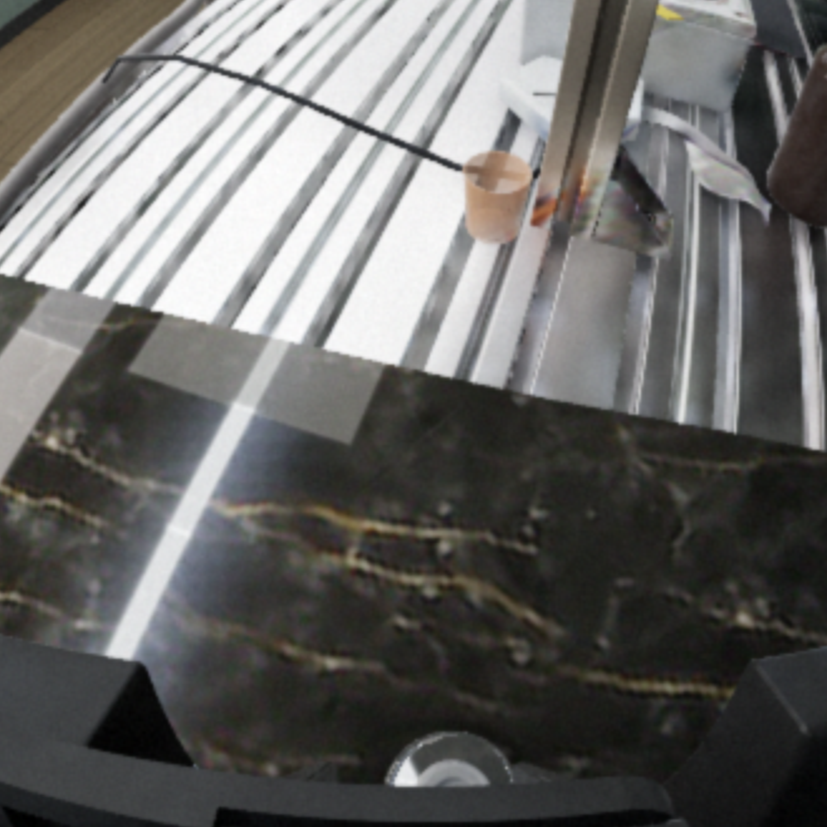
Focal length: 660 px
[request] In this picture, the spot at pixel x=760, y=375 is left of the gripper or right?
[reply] right
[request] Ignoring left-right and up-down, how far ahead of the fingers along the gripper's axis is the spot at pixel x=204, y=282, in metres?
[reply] 0.166
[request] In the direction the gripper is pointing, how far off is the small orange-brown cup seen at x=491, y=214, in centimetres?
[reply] 16.6
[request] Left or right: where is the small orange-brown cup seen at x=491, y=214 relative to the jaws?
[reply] right
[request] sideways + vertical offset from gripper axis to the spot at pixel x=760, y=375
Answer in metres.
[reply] right by 0.137 / up by 0.065
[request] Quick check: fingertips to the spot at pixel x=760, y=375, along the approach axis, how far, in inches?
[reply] 5.0
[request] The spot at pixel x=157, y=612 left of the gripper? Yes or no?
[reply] yes
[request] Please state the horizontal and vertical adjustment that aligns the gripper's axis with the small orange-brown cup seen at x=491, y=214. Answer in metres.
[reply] right by 0.028 / up by 0.124
